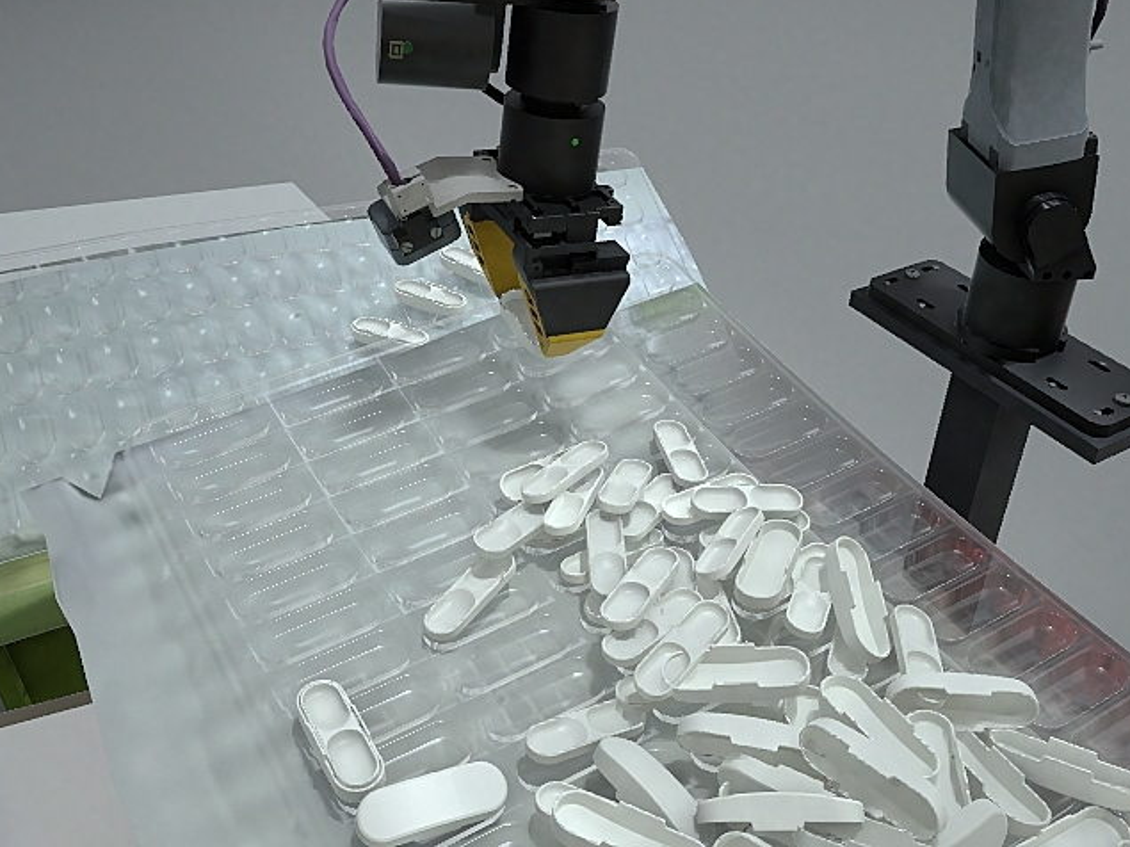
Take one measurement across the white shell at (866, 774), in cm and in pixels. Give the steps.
Actual span: about 7.1 cm
Endpoints: (802, 728), (944, 829)
Span in pixels = sqrt((944 - 802)^2 + (829 - 728)^2) = 174 px
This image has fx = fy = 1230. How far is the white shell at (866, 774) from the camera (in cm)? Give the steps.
Depth = focal length * actual span / span in pixels = 1230 * 7.1 / 174 = 50.2 cm
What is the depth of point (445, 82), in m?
0.649
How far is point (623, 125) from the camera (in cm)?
267.3
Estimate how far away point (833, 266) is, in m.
2.160
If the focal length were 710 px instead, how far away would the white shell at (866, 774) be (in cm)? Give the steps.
Depth = focal length * actual span / span in pixels = 710 * 7.1 / 174 = 29.0 cm
